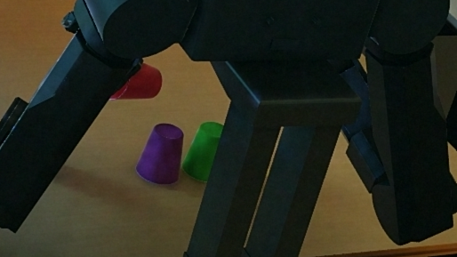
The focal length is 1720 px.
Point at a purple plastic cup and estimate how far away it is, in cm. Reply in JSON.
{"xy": [168, 145], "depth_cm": 286.6}
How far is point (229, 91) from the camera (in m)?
2.258
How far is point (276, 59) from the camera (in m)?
2.290
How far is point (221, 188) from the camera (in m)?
2.312
